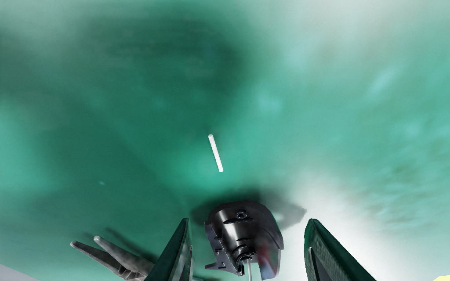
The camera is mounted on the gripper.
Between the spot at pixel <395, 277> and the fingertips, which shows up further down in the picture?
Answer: the spot at pixel <395, 277>
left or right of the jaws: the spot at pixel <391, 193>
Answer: right
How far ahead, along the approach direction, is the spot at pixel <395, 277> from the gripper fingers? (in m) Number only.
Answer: 0.022
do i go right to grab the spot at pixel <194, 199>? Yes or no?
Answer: no
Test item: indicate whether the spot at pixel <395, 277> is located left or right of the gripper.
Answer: right
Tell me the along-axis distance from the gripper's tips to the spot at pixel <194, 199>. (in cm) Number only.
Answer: 0.5
